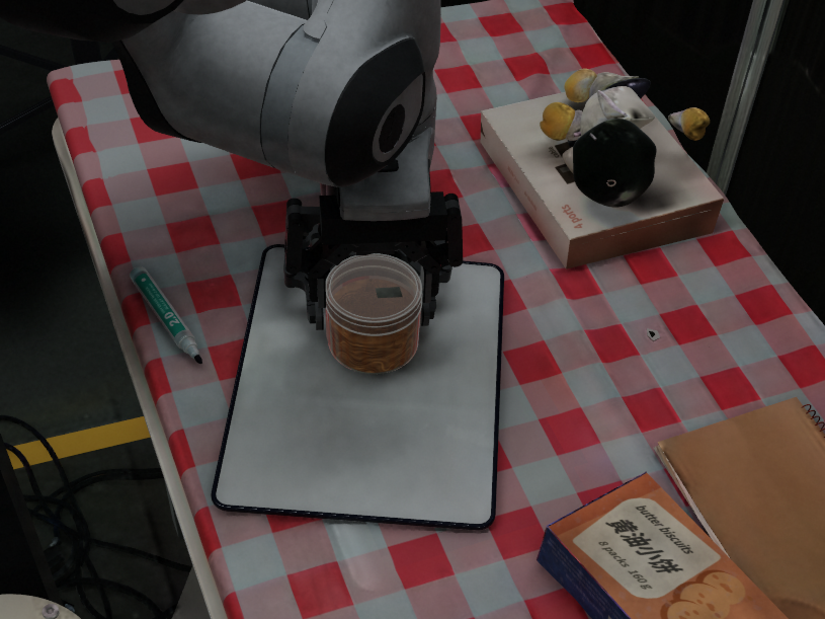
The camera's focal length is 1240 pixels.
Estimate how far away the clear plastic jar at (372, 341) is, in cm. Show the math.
Physical size ≈ 7.9 cm
Opposite edges: (327, 340), (418, 343)
Size in pixels = √((418 − 327)² + (343 − 340)²) = 91 px
Depth = focal length × physical size ÷ size in pixels = 1240 × 7.9 ÷ 91 = 107.6 cm
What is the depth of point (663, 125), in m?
1.347
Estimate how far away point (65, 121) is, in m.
1.255
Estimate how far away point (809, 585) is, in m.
0.981
